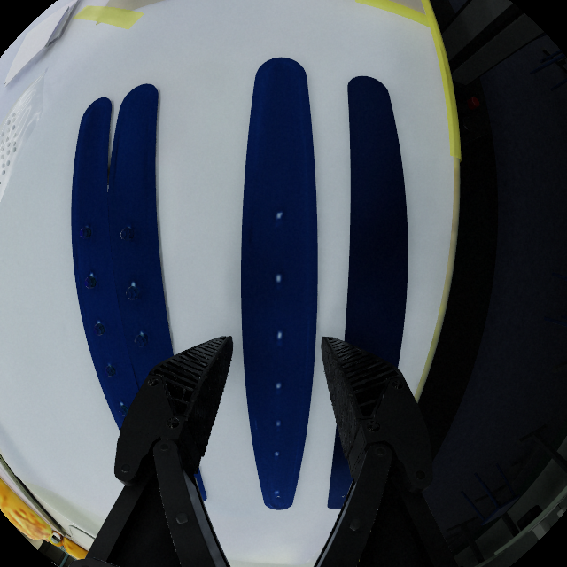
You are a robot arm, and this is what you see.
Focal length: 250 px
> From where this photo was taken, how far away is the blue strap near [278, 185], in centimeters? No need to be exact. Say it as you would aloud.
Fourteen centimetres.
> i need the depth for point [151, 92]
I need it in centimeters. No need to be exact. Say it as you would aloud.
Twelve centimetres.
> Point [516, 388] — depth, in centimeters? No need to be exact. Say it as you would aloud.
One hundred five centimetres.
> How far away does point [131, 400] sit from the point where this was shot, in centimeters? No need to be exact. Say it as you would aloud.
Seventeen centimetres.
